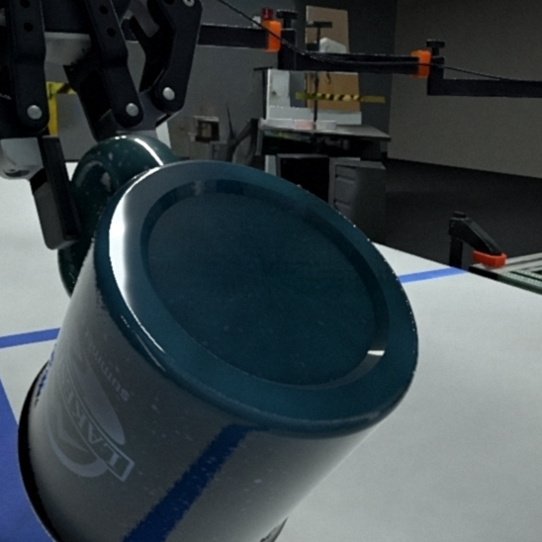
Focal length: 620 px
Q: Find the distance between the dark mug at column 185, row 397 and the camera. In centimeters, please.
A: 13.6
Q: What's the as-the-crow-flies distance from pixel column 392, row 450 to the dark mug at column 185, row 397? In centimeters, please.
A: 23.3
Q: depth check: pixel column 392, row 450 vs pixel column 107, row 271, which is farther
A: pixel column 392, row 450
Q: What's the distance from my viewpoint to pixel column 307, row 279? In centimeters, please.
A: 18.0
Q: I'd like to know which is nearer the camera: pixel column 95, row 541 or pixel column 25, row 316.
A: pixel column 95, row 541
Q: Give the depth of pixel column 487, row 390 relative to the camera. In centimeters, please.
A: 41.7
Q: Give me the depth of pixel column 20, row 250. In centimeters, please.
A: 72.9
